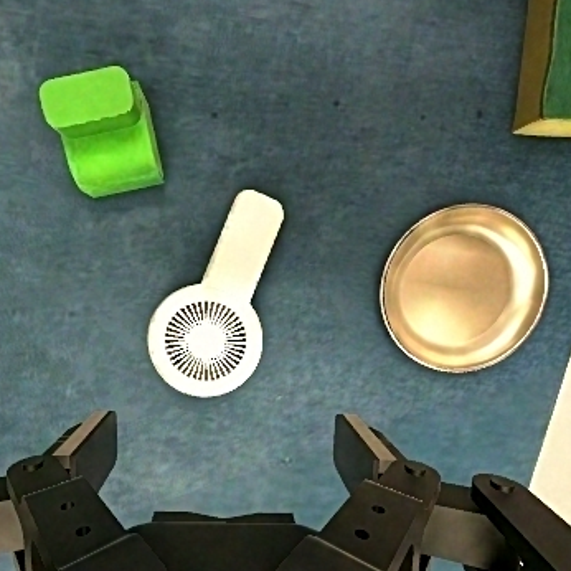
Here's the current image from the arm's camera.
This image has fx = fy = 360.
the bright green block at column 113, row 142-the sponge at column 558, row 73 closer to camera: the bright green block
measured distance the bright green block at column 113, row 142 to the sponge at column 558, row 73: 32.8 centimetres
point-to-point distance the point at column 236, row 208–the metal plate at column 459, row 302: 20.9 centimetres
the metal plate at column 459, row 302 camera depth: 33.9 centimetres
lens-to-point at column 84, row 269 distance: 28.4 centimetres
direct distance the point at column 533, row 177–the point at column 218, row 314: 28.7 centimetres
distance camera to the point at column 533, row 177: 34.9 centimetres
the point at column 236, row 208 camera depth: 28.5 centimetres
